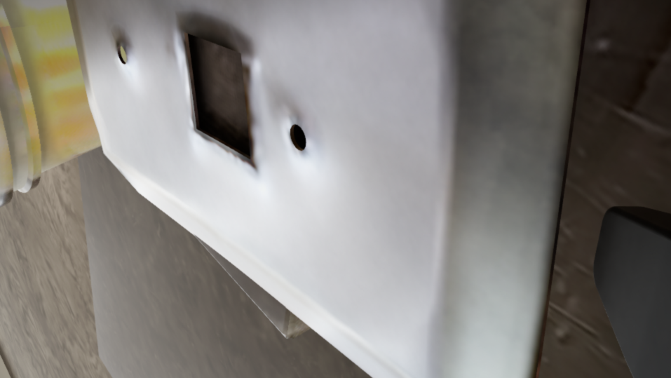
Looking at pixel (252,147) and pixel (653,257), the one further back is pixel (252,147).
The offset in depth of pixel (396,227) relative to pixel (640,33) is -32 millimeters.
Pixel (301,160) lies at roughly 104 millimeters from the camera.
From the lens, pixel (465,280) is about 84 millimeters away.
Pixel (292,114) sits 102 millimeters from the camera.
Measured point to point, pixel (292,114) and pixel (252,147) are 16 millimeters apart.
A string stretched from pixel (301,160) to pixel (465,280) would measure 35 millimeters.
